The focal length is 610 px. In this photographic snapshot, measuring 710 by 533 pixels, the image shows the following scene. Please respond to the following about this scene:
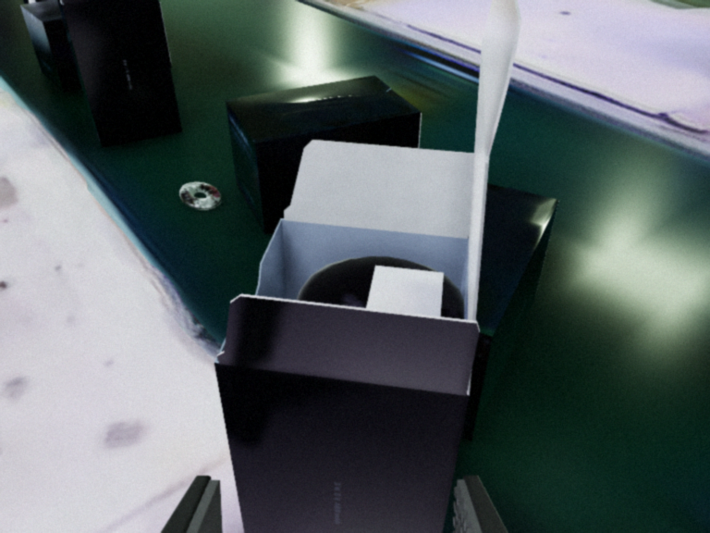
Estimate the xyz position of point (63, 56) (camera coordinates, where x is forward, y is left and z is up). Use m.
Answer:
(0.583, 0.280, 0.201)

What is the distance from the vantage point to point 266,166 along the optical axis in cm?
38.1

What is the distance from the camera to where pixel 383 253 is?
0.221 m

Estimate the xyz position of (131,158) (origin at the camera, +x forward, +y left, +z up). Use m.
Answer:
(0.497, 0.183, 0.088)

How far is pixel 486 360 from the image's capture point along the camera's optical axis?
0.248m

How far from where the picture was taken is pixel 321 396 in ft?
0.538

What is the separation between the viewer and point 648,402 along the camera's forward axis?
0.986ft

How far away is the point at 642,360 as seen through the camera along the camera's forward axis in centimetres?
32.3

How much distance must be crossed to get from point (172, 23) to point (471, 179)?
2.316ft

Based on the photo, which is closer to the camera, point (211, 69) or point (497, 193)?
point (497, 193)

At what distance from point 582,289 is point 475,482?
0.731 ft

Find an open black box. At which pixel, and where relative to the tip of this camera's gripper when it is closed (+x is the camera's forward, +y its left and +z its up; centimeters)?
[359,378], offset (-3.6, -0.6, 4.2)

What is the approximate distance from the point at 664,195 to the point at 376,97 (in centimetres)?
22.7

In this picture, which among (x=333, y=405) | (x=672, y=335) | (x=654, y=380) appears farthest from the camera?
(x=672, y=335)

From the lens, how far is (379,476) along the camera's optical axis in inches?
7.12

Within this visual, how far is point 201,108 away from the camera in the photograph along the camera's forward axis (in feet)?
1.886

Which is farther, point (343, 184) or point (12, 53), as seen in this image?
point (12, 53)

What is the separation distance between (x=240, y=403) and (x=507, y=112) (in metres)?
0.472
